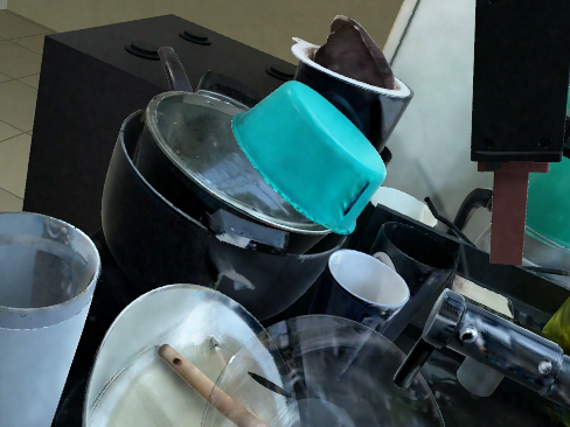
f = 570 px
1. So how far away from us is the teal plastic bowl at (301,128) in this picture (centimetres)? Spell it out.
Fifty-two centimetres.
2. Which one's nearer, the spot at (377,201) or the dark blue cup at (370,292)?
The dark blue cup at (370,292).
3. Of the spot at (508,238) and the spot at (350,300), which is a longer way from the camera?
The spot at (350,300).
